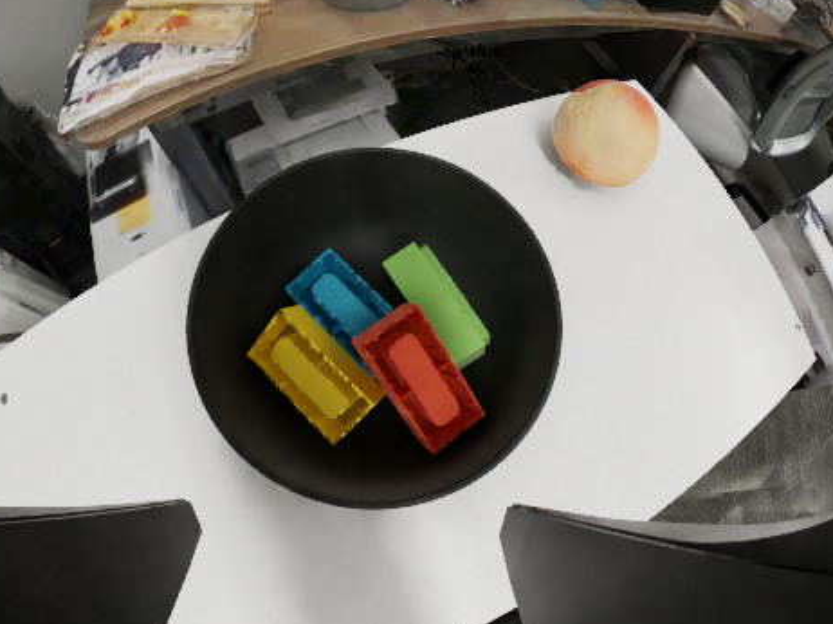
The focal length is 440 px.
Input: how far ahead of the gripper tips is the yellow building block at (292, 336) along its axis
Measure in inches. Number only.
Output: 4.9
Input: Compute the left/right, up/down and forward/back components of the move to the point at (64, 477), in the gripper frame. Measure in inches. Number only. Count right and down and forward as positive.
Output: [-7.8, 3.8, 3.8]
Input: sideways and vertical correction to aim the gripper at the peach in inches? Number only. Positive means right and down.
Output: [5.7, -3.6]
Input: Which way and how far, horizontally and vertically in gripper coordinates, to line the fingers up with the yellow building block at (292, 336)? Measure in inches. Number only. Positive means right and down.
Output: [-1.4, 0.5]
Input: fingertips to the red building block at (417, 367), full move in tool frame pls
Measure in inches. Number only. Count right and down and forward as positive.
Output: [1.0, 0.7, 4.0]
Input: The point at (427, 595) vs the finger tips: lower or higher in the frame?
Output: lower
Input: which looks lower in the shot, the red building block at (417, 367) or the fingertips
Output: the fingertips
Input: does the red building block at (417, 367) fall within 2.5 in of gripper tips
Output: no
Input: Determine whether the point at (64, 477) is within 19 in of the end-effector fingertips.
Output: yes
